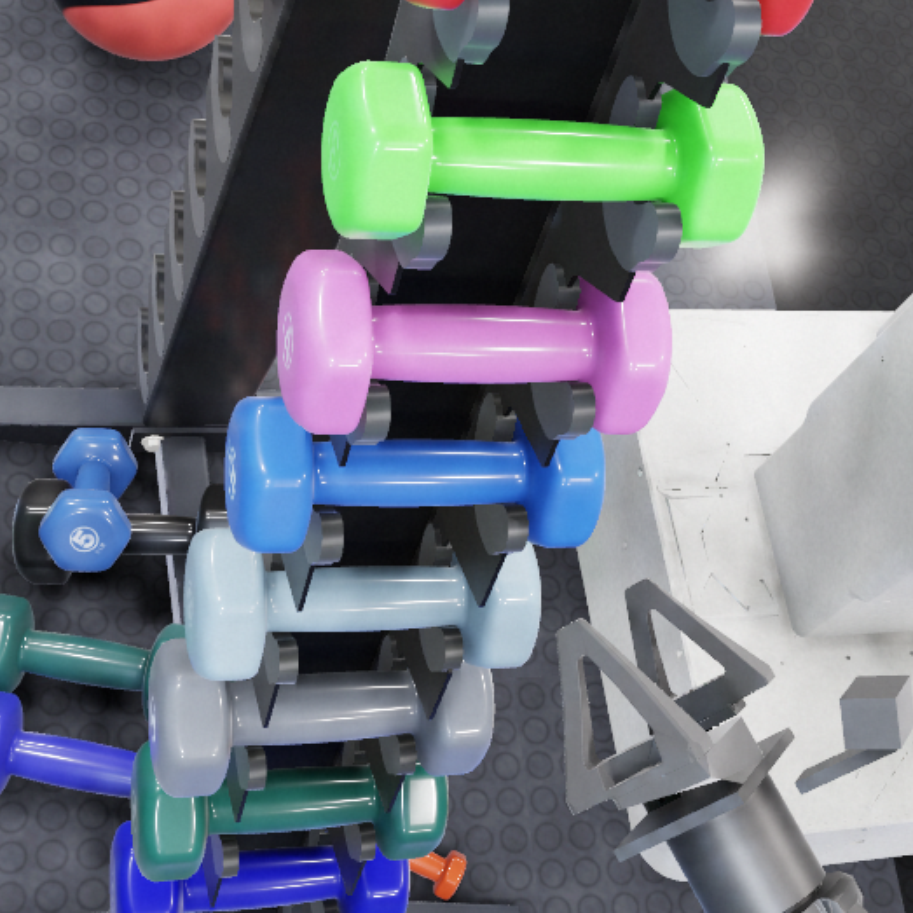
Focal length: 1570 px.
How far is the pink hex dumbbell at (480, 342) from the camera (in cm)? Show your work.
True span ≈ 16.2 cm
Endpoints: (278, 342), (672, 342)
Span in the image = 672 - 278 = 394 px
Distance = focal length * true span / span in the image = 1570 * 16.2 / 394 = 64.6 cm
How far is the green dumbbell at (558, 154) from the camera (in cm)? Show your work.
True span ≈ 16.1 cm
Endpoints: (321, 148), (764, 160)
Span in the image = sqrt((764 - 321)^2 + (160 - 148)^2) = 443 px
Distance = focal length * true span / span in the image = 1570 * 16.1 / 443 = 57.1 cm
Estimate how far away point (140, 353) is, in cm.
150.2
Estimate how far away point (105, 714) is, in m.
1.42
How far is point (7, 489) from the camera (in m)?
1.49
